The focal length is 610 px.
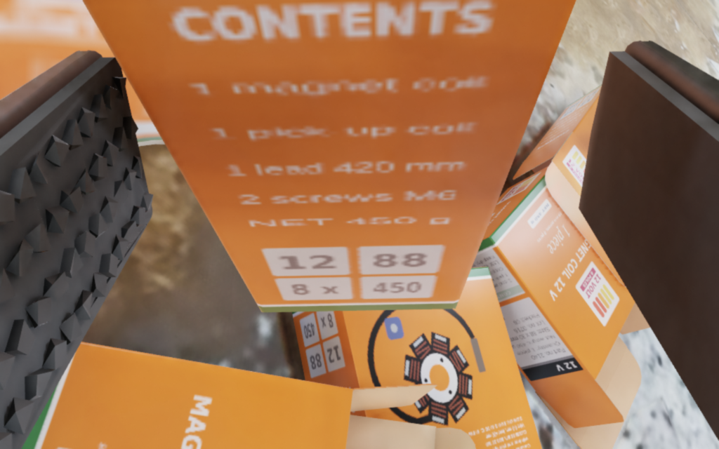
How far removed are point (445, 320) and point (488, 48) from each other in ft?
0.856

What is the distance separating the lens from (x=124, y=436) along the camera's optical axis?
20.4cm

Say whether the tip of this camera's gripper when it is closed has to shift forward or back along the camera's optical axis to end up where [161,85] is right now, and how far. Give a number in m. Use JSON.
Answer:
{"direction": "back", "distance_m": 0.021}

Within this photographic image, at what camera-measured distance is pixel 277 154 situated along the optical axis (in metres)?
0.081

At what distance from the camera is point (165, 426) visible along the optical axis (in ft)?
0.682

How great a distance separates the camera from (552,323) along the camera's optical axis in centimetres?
35.9

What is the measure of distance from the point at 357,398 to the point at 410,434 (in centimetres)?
3.9

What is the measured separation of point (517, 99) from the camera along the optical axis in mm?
70

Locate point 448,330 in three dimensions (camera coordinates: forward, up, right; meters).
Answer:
(0.311, -0.054, 0.045)

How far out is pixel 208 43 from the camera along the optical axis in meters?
0.061

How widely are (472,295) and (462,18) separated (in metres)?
0.282

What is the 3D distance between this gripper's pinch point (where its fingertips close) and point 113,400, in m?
0.164

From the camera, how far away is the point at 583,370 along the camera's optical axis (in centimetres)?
36.2

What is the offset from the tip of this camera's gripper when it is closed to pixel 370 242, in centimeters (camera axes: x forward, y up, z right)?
(1.9, -1.6, 0.1)

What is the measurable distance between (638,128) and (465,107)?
2.1 centimetres

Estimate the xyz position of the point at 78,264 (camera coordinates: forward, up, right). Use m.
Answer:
(0.068, -0.004, -0.031)

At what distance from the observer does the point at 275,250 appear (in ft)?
0.361

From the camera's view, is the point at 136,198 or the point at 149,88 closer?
the point at 149,88

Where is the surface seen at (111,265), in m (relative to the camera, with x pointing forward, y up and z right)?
(0.077, -0.005, -0.031)

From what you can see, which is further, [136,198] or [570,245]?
[570,245]

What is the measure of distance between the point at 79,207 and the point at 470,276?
0.283m

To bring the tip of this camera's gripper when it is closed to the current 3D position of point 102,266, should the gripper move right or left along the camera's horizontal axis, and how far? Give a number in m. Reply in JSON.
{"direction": "left", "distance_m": 0.033}

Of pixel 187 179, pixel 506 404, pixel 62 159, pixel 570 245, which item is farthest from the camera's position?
pixel 570 245

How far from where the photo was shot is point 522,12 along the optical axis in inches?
2.29

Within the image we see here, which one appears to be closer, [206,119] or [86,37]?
[206,119]

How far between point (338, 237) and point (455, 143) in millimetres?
33

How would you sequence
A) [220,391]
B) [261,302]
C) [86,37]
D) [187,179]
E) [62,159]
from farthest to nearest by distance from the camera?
[86,37]
[220,391]
[261,302]
[187,179]
[62,159]
